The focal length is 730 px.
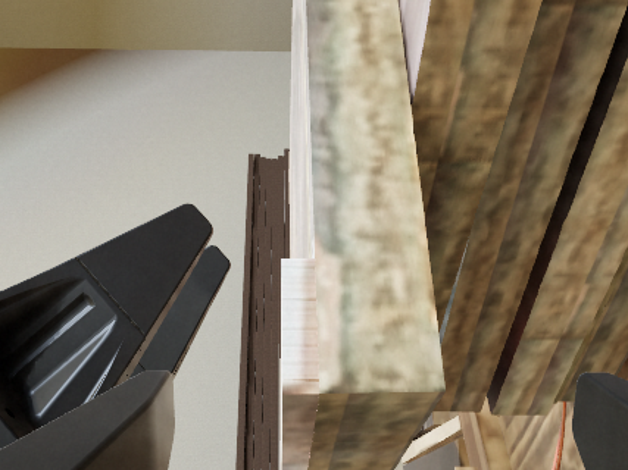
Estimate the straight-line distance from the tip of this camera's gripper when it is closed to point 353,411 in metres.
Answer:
0.02

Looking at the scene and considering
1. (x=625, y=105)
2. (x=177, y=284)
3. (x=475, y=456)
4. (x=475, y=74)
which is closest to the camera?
(x=475, y=74)

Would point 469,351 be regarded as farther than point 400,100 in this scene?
Yes

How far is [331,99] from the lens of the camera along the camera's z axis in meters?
0.15

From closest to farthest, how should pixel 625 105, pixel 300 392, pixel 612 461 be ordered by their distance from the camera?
1. pixel 612 461
2. pixel 300 392
3. pixel 625 105

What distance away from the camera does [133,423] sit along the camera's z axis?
8.5 cm

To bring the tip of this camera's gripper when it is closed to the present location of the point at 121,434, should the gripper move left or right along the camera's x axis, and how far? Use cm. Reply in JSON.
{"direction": "left", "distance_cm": 3.1}

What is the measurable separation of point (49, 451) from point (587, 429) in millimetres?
73

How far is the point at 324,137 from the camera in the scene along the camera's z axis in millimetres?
143

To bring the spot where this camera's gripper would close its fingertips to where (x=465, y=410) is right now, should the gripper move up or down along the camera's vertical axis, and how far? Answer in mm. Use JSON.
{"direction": "down", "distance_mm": 37}

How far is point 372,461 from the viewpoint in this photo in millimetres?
163

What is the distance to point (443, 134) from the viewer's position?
157 mm

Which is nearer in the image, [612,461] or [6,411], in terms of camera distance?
[612,461]

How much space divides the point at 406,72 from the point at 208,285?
145 mm

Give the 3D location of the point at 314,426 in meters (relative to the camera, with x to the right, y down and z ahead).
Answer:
(0.000, 0.036, 0.135)

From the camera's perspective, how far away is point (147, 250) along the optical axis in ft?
0.64

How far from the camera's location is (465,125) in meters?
0.16

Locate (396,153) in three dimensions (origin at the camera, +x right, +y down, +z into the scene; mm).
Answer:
(16, -16, 142)

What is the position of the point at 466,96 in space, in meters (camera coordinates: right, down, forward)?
(0.032, -0.029, 0.149)

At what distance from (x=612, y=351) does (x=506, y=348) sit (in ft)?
0.13

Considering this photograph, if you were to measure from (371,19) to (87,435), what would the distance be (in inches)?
4.41

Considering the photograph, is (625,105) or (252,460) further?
(252,460)

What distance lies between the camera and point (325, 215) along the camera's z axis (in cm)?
13.4

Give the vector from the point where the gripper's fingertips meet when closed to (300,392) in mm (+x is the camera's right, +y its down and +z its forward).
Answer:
(-11, 0, 8)

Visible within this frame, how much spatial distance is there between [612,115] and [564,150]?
14 mm

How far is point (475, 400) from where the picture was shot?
0.834 ft

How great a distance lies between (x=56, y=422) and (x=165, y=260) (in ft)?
0.37
